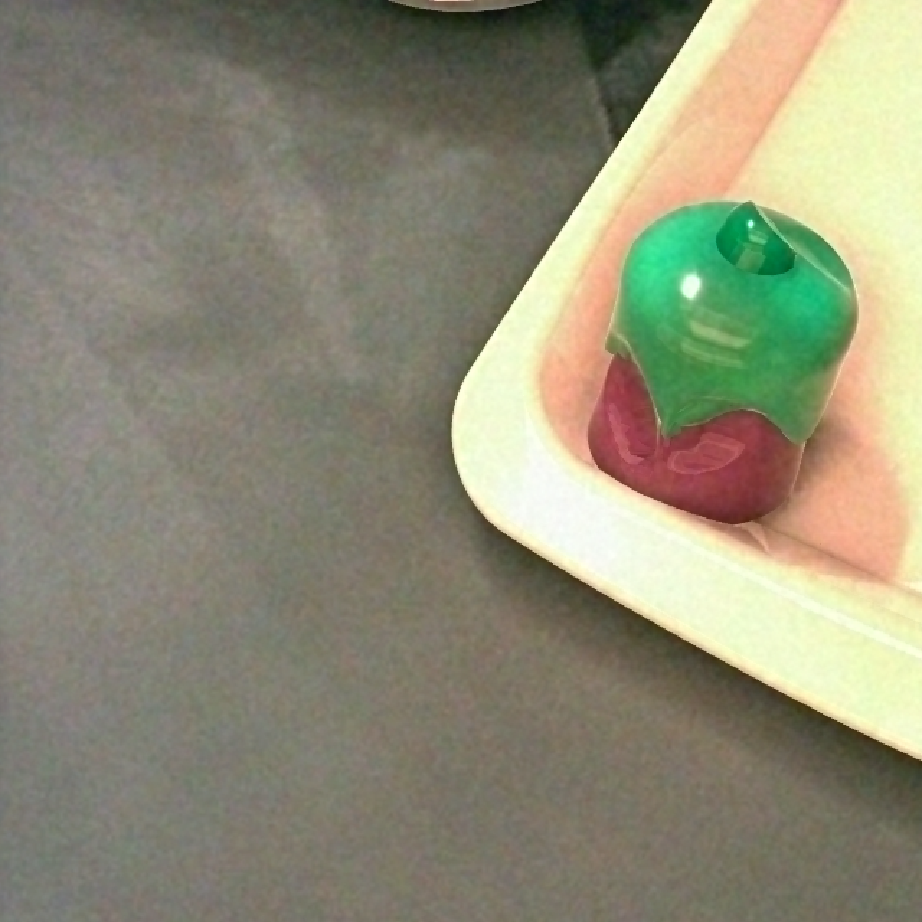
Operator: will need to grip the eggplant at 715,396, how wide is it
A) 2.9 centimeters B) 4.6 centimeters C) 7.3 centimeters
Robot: A)
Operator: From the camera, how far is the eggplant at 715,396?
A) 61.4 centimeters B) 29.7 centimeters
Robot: A)
